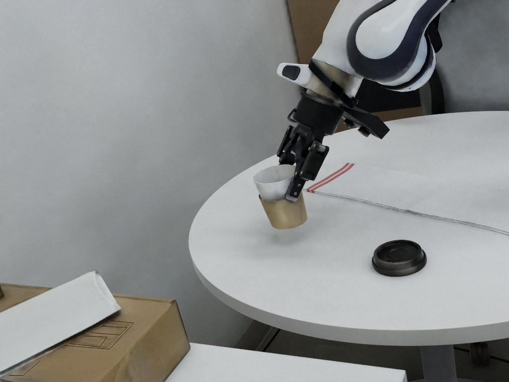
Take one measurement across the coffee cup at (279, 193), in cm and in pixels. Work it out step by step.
True span ≈ 11.3 cm
Edge pixels: (272, 166), (289, 228)
Span in pixels = √((289 - 272)² + (228 - 166)²) = 64 px
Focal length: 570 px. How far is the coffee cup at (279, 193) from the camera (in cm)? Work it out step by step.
Depth = focal length × true span / span in pixels = 570 × 11.3 / 64 = 100.6 cm
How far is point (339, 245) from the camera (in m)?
0.96
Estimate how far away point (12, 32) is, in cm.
112.5
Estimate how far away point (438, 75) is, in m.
1.51
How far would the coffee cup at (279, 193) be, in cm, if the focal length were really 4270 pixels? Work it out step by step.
Depth = focal length × true span / span in pixels = 4270 × 11.3 / 64 = 753.9 cm
